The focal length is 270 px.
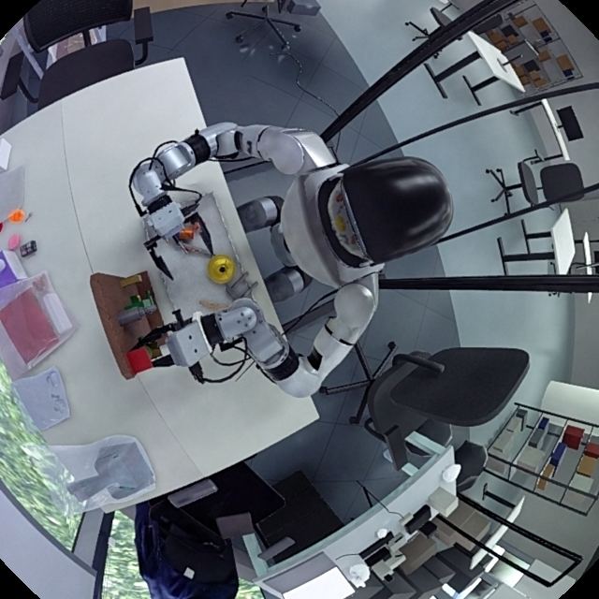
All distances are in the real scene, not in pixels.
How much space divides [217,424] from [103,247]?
21.61 inches

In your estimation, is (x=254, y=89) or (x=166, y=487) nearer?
(x=166, y=487)

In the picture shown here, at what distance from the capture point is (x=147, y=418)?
1.944ft

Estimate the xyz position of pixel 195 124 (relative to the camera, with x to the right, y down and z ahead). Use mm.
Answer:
(-289, -486, 609)

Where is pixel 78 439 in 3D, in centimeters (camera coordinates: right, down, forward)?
(-61.2, 38.7, 50.7)

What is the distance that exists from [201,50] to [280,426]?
223.4cm

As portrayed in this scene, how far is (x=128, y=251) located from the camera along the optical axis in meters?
0.570

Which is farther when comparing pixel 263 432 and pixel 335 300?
pixel 263 432

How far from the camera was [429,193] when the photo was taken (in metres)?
0.227

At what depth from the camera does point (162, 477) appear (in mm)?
601

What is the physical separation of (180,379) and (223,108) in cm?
155.5

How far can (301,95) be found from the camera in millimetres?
1530

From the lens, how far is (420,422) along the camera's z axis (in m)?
1.374

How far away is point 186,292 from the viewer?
2.057ft

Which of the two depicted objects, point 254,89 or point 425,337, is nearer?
point 254,89

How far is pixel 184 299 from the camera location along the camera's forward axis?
2.053ft

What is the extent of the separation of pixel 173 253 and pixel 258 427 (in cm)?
52.3
